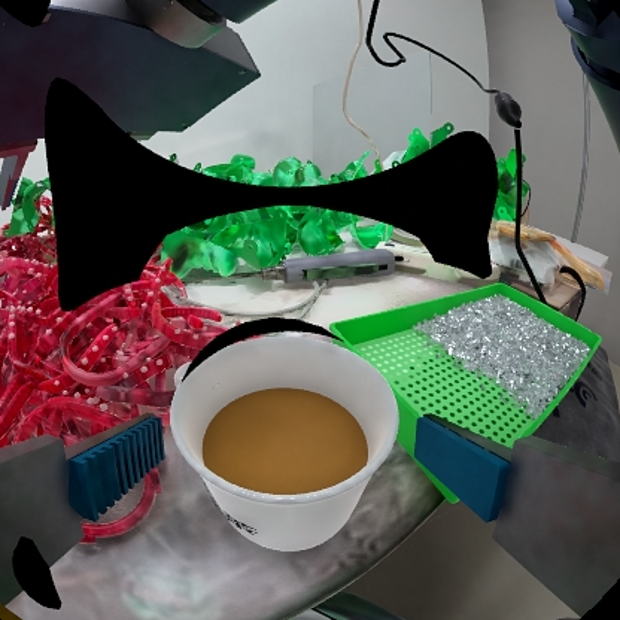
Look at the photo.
Distance, please: fingertips to the surface at <277, 404>. -> 0.031 meters.
Which direction and how far sideways to align the fingertips with the surface at <343, 607>? -> 0.039 meters to the right.
From this vantage point, how far off is the surface at <343, 607>? -> 0.129 meters.
which way in the cam pic up or down so the jaws face the surface at <343, 607> -> Down.
